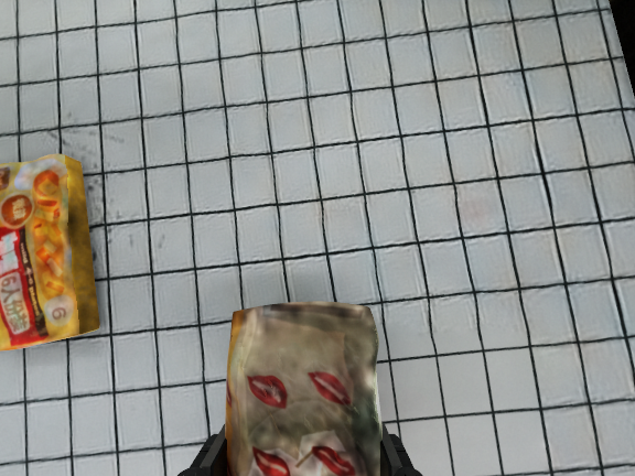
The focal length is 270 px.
Q1. Camera-to-yellow snack box at (x=60, y=269) range?
A1. 214 mm

Q2. What depth would a depth sensor at the camera report for pixel (x=572, y=313)?
A2. 221 mm

Q3. Which one is closer to the lens, pixel (x=394, y=417) or pixel (x=311, y=456), in this image?
A3. pixel (x=311, y=456)

Q4. How far off is pixel (x=232, y=279) from whoever took this picture?
A4. 232 mm

Q5. Distance of pixel (x=409, y=181) from the lens?
A5. 234 mm

